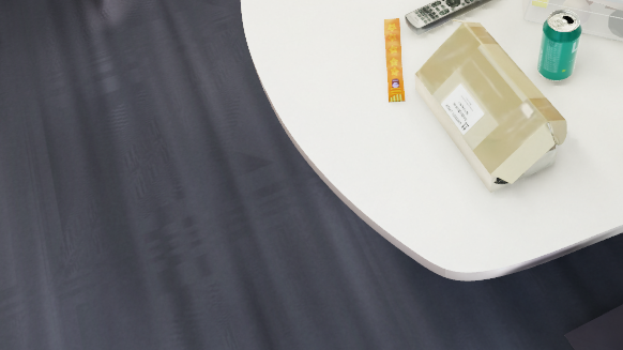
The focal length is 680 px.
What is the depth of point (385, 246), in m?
1.917
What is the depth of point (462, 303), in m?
1.799
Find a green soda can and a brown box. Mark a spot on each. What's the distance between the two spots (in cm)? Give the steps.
Green soda can: pixel (561, 48), depth ≈ 115.9 cm
Brown box: pixel (470, 76), depth ≈ 113.4 cm
Gap in the image plane ≈ 16.5 cm
Depth gap = 115.9 − 113.4 = 2.5 cm
Distance = √(gap in the image plane² + depth gap²) = √(16.5² + 2.5²) = 16.7 cm
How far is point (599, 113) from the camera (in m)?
1.182
